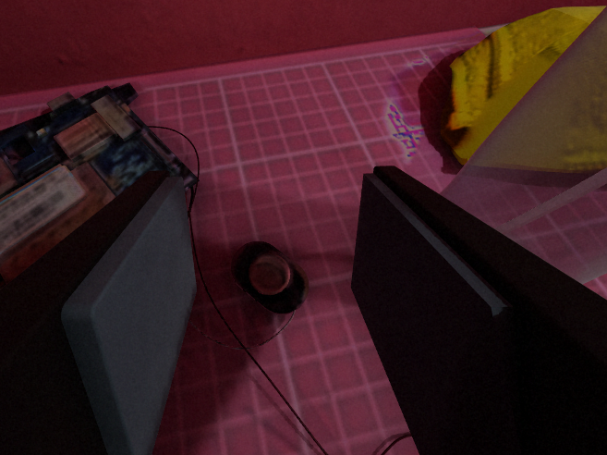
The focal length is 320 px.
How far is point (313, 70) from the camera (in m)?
0.148
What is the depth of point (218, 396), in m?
0.084
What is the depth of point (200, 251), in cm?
10.5
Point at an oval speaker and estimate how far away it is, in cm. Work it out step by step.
Location: (291, 289)
Edges: (237, 250), (302, 304)
Apparent size = √((302 - 237)² + (304 - 250)²) = 85 px
Actual size ≈ 2.5 cm
Depth = focal length · actual size / apparent size = 320 · 2.5 / 85 = 9.4 cm
